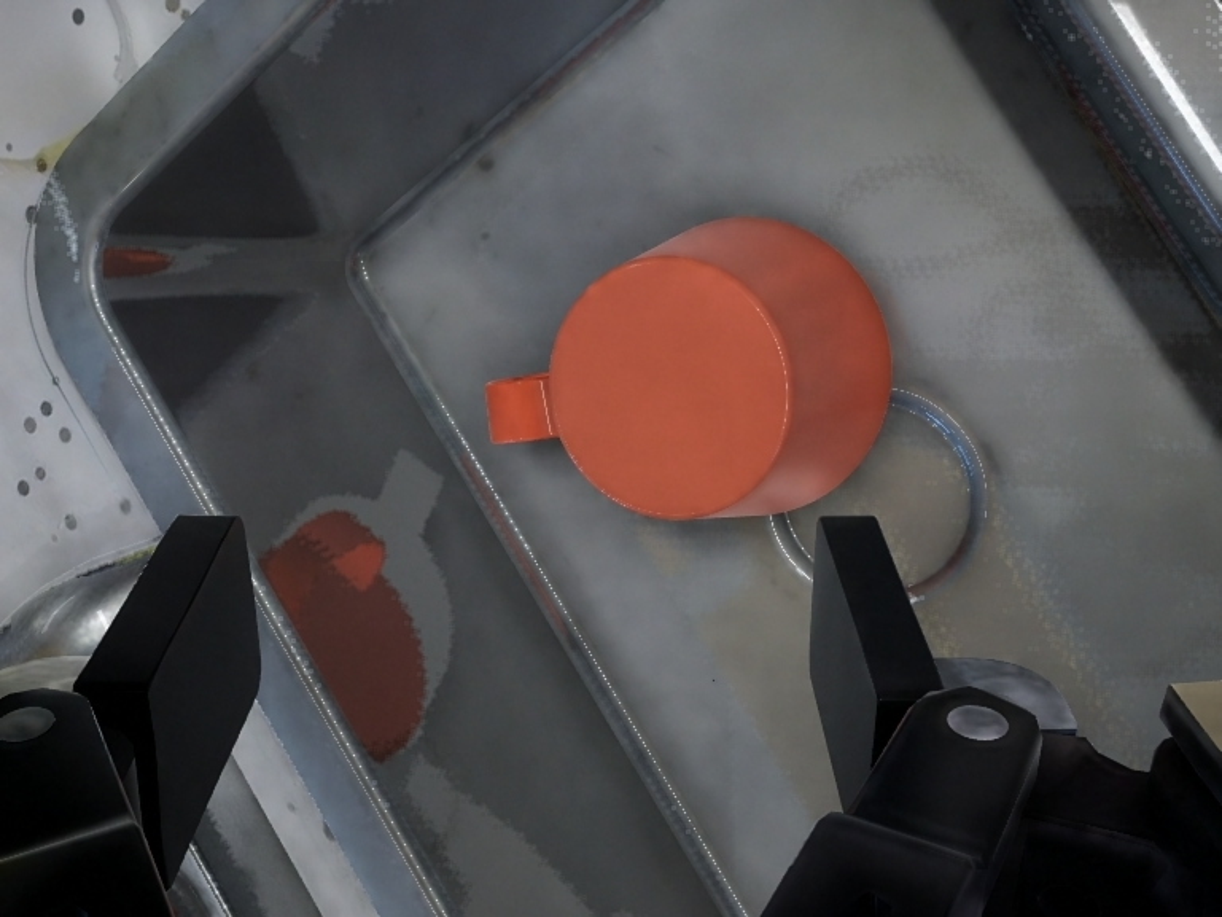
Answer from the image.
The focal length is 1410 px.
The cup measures 63 millimeters across.
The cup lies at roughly 229 millimeters from the camera.
